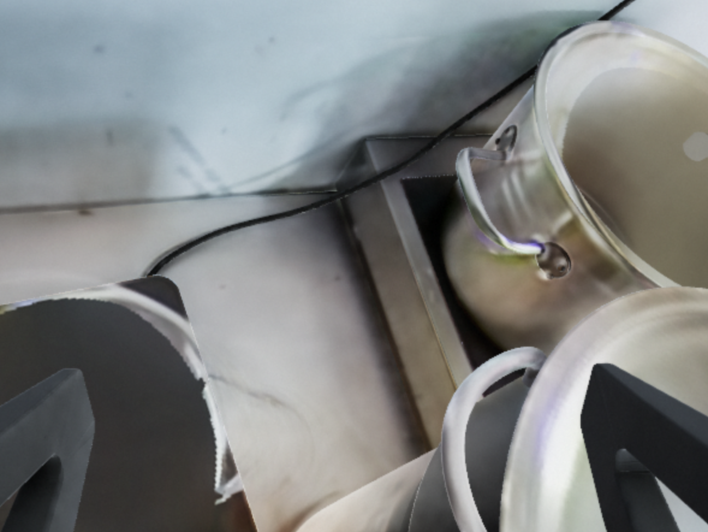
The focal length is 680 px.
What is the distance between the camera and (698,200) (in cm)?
77.7

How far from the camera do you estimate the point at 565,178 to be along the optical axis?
545mm

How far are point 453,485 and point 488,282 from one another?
1.473 ft

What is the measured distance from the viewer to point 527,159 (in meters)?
0.597

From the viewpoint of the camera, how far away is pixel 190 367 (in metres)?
0.638

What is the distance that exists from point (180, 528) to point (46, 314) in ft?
0.740

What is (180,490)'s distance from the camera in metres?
0.585

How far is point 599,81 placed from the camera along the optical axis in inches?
29.19

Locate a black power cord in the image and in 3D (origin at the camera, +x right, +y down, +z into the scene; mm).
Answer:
(177,252), at (-194, -15, 742)

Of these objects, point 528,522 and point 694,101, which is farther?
point 694,101

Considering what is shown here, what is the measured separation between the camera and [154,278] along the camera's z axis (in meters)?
0.664

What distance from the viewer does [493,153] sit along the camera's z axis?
2.007 ft

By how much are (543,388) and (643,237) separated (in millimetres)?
647

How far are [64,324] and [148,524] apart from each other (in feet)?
0.633

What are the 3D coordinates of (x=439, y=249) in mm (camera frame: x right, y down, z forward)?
(94, -18, 749)

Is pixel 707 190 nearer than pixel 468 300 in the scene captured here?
No

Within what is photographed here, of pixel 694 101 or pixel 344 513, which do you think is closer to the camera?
pixel 344 513

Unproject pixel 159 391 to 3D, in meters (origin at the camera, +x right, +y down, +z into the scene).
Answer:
(-0.178, 0.115, 0.616)
